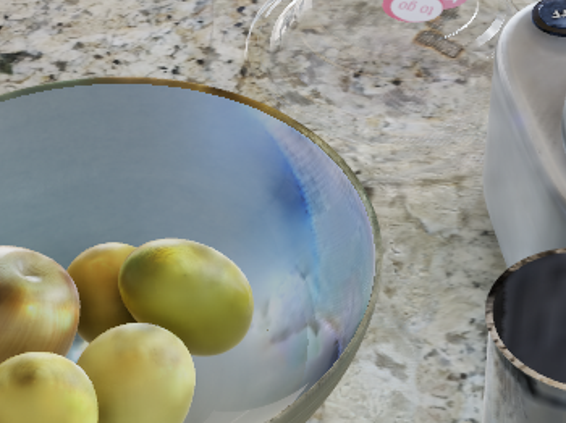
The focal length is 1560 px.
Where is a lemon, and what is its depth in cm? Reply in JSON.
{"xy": [180, 304], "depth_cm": 80.1}
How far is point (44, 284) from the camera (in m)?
0.806
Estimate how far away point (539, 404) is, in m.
0.665
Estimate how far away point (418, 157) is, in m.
0.986
